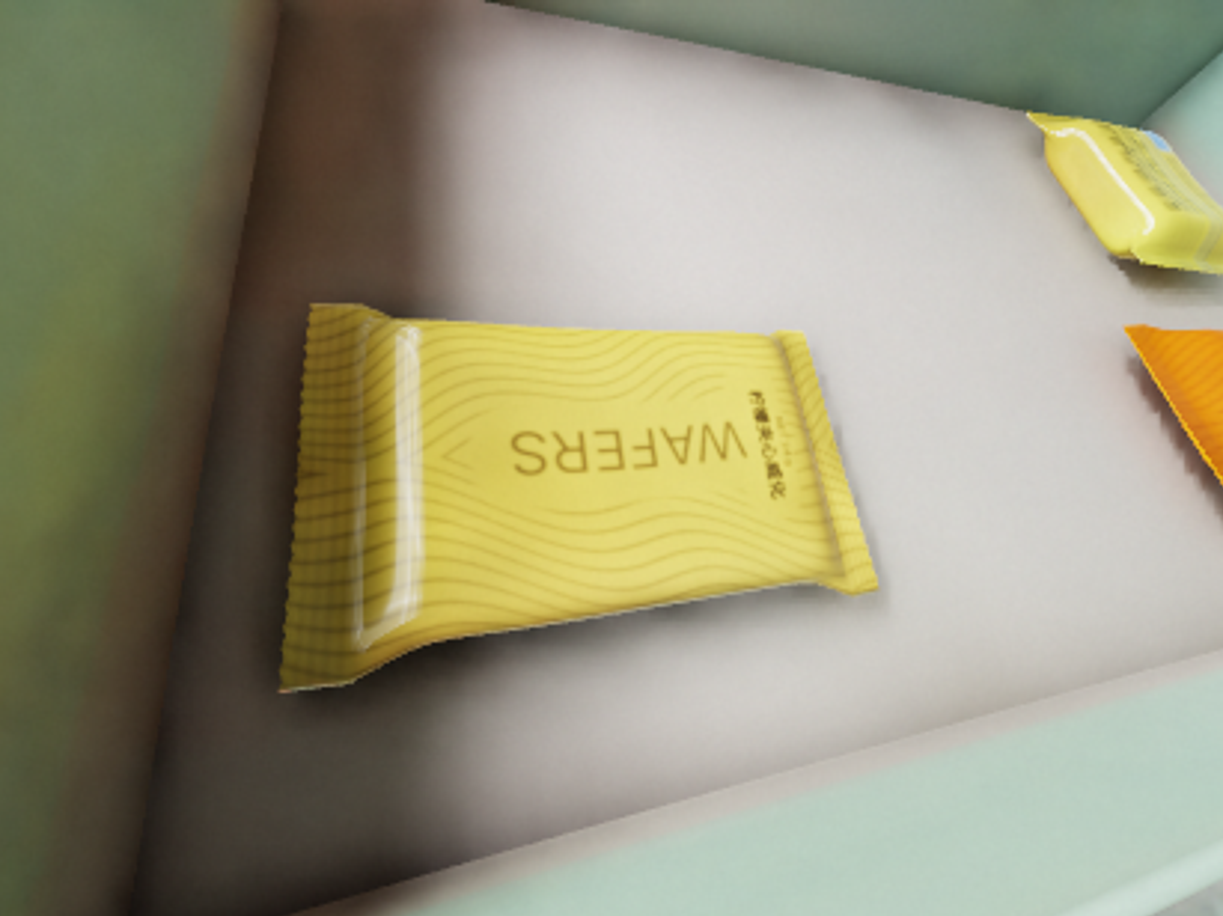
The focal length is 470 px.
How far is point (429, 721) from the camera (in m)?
0.073
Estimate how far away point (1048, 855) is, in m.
0.045
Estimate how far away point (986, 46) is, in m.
0.180
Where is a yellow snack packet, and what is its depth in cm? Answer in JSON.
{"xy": [1176, 212], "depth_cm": 16.0}
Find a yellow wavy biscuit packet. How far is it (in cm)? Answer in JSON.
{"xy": [391, 551], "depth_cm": 6.9}
